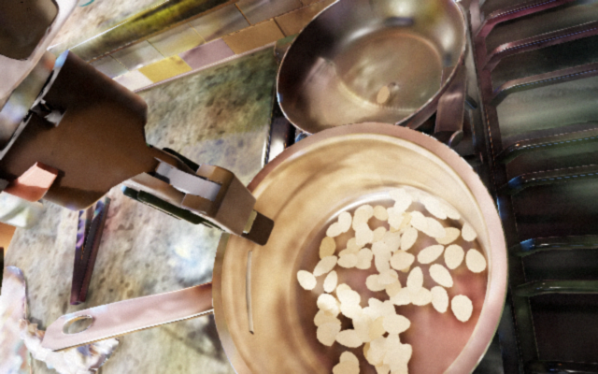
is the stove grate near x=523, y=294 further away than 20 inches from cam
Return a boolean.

False

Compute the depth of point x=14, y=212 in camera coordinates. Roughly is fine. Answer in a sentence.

It's about 28 inches away.

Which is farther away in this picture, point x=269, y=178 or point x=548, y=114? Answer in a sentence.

Point x=548, y=114 is further away.

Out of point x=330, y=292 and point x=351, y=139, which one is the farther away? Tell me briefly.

Farther: point x=330, y=292

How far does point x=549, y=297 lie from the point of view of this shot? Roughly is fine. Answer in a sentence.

The camera is 13 inches from point x=549, y=297.

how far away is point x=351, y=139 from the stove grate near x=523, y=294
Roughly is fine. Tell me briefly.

Estimated: 8 inches.

